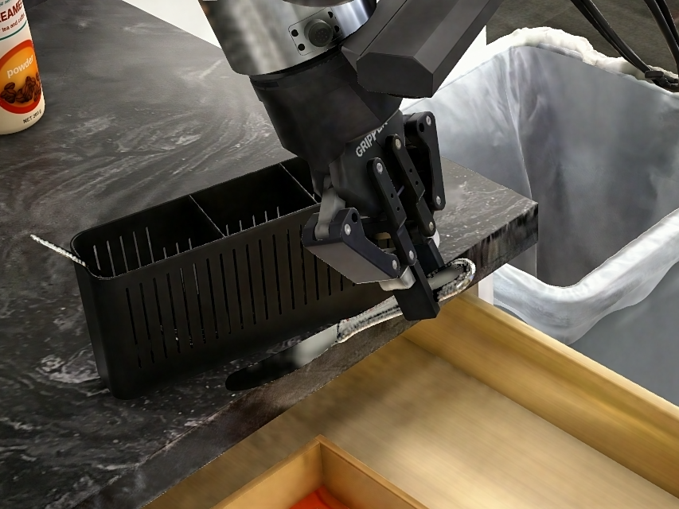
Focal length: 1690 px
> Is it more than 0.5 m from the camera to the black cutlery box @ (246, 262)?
Yes
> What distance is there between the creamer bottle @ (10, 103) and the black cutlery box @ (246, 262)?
In the real scene, the creamer bottle @ (10, 103) and the black cutlery box @ (246, 262) are separated by 0.40 m, point to point.
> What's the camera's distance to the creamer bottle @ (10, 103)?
The creamer bottle @ (10, 103) has a depth from the camera of 1.46 m.
